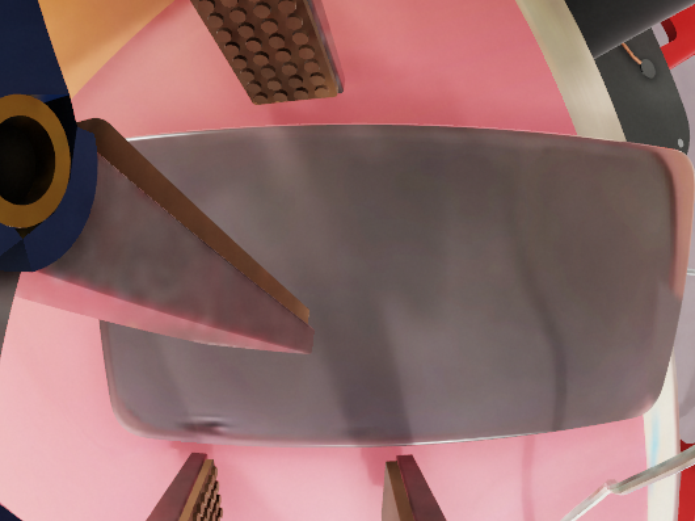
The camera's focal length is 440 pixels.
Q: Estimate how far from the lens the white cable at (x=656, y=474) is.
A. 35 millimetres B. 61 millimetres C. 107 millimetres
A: B. 61 millimetres
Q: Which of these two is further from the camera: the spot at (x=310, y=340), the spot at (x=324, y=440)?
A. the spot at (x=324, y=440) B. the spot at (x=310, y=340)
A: A. the spot at (x=324, y=440)
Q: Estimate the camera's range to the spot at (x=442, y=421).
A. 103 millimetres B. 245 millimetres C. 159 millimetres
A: A. 103 millimetres
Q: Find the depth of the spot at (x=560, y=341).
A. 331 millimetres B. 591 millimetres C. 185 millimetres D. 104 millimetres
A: D. 104 millimetres
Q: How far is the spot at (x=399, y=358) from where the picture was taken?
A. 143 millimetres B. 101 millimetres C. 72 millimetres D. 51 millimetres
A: B. 101 millimetres
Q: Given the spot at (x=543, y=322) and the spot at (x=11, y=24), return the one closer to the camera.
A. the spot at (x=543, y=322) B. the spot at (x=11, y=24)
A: B. the spot at (x=11, y=24)
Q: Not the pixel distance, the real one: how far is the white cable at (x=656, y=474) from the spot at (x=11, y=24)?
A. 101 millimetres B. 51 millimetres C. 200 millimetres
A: A. 101 millimetres
